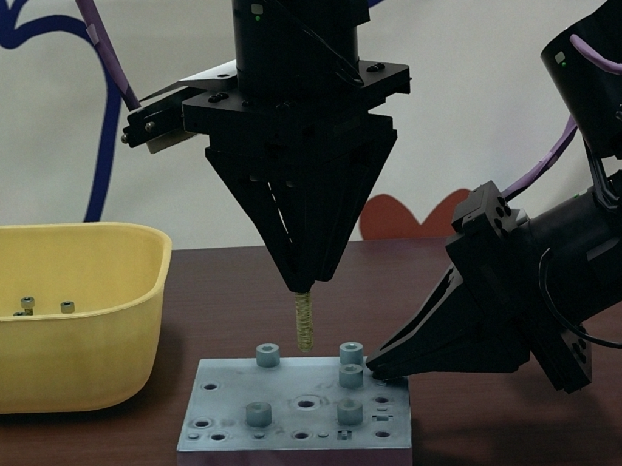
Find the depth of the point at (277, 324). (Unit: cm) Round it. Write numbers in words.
one hundred two centimetres
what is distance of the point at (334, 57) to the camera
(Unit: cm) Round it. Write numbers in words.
seventy-four centimetres
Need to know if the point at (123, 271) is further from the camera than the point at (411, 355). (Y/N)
Y
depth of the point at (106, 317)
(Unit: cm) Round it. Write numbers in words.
eighty-seven centimetres
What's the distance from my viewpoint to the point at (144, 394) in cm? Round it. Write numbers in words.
ninety-two centimetres
